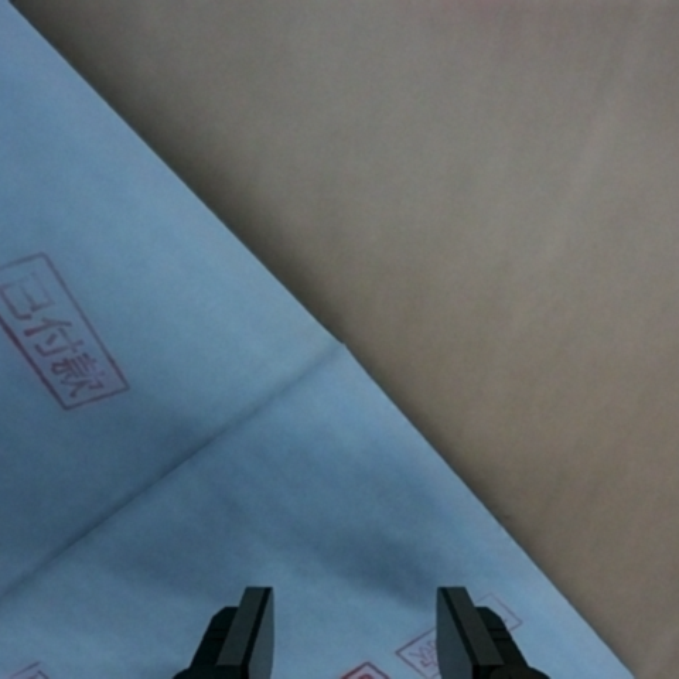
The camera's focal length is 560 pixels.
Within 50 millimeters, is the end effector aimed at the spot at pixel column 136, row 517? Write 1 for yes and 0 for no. 0
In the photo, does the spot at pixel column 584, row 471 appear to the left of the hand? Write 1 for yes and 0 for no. 0
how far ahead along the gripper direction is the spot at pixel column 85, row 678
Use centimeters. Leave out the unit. 3.0
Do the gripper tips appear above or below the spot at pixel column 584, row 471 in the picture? below
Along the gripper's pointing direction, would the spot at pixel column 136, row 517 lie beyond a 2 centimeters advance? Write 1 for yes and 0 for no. 0
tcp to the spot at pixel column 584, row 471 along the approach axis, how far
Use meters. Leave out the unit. 0.011
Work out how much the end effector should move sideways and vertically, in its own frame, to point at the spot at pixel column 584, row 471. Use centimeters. right 6.3, up 3.9
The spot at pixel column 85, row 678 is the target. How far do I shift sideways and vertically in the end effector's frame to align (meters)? left 0.083, down 0.032
